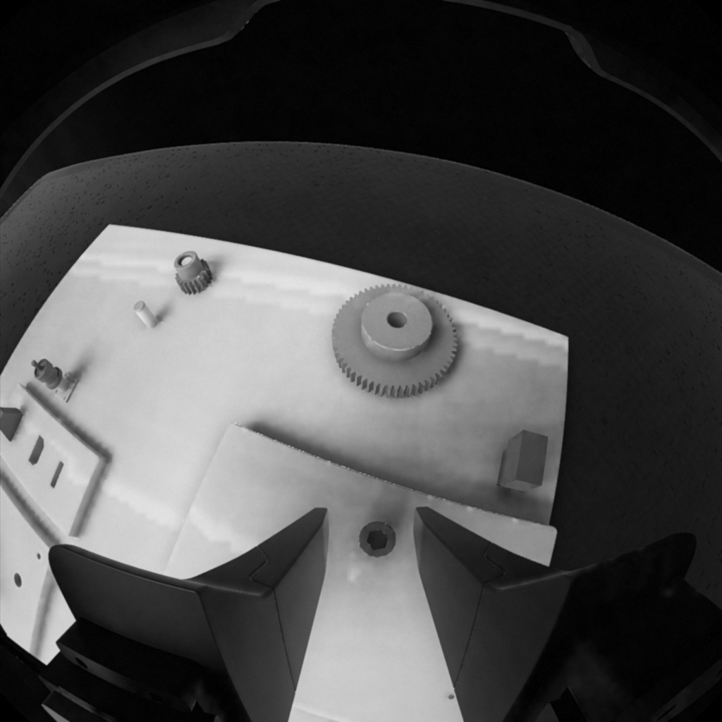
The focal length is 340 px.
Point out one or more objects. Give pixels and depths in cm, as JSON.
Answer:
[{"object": "small grey gear", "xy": [197, 277], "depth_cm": 18.4}, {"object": "large grey gear", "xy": [367, 344], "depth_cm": 15.7}, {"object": "grey block plug", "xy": [528, 476], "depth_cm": 11.4}, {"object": "small grey bolt", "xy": [374, 536], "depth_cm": 10.8}, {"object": "dark grey stepped cylinder", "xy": [43, 367], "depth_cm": 13.7}, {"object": "small grey block", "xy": [13, 414], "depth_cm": 13.1}]

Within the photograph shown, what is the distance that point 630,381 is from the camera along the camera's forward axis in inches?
6.62

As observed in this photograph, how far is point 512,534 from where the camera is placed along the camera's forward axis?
0.12 meters

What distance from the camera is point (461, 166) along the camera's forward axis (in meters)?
0.27

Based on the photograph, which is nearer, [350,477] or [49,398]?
[350,477]

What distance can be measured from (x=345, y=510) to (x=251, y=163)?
311 millimetres

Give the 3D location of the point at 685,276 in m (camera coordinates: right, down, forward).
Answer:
(0.329, -0.086, 0.221)

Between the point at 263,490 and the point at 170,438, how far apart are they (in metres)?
0.06

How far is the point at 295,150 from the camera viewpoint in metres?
0.29

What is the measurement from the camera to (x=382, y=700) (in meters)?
0.08

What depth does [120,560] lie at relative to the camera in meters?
0.12

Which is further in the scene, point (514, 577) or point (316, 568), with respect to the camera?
point (316, 568)

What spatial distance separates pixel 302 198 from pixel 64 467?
0.25m

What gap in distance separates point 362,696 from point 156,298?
0.790 feet

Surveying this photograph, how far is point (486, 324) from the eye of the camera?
0.18 metres

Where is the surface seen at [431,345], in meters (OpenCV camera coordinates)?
(0.034, -0.007, 0.161)

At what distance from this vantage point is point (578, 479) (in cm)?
14.3

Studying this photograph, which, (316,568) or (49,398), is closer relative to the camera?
(316,568)
